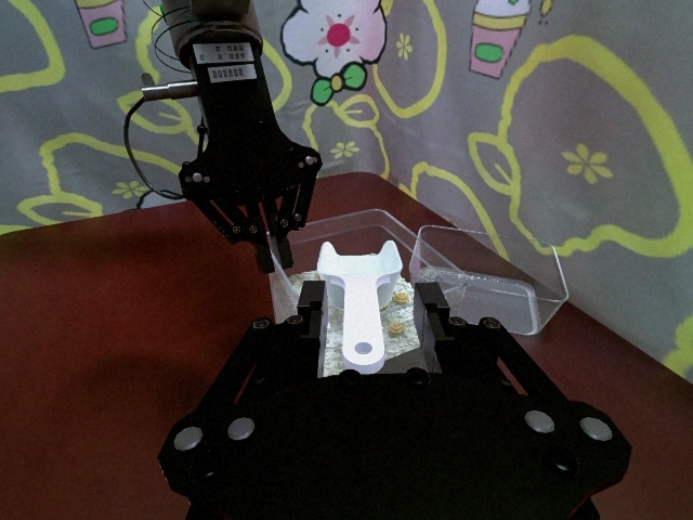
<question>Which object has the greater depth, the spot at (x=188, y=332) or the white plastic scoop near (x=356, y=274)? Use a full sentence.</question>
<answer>Of the pair the spot at (x=188, y=332) and the white plastic scoop near (x=356, y=274), the one farther out is the spot at (x=188, y=332).</answer>
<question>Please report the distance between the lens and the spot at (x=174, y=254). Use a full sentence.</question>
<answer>Looking through the camera, the spot at (x=174, y=254) is about 47.2 centimeters away.</answer>
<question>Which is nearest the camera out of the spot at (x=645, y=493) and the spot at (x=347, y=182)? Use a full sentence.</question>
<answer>Between the spot at (x=645, y=493) and the spot at (x=347, y=182), the one closer to the camera is the spot at (x=645, y=493).</answer>
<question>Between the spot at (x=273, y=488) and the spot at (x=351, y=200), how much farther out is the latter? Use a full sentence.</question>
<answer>The difference in camera distance, the spot at (x=351, y=200) minus the spot at (x=273, y=488), is 53.9 centimeters.</answer>
